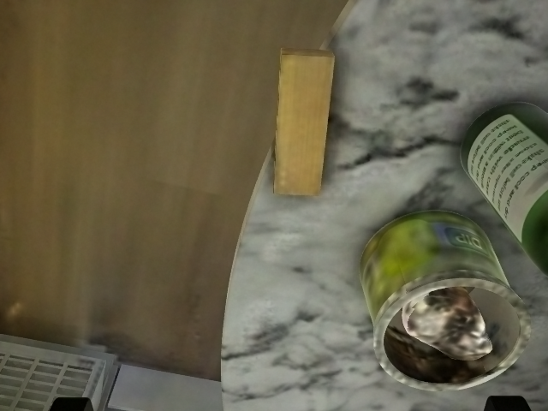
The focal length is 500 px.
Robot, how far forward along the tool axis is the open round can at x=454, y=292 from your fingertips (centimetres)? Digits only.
11.9
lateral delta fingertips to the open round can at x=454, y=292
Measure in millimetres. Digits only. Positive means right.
+90
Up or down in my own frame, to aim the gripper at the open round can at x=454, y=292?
down
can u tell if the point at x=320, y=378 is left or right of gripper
right
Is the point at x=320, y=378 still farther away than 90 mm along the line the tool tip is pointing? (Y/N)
Y.
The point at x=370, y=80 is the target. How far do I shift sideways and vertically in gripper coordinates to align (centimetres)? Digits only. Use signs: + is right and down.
(+4.5, -3.1)
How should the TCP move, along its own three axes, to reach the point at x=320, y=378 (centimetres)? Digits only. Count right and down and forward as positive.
(+3.0, +18.9, +17.0)
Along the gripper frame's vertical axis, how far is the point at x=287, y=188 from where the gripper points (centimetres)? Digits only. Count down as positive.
+2.4
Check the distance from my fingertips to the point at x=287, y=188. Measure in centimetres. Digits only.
15.3
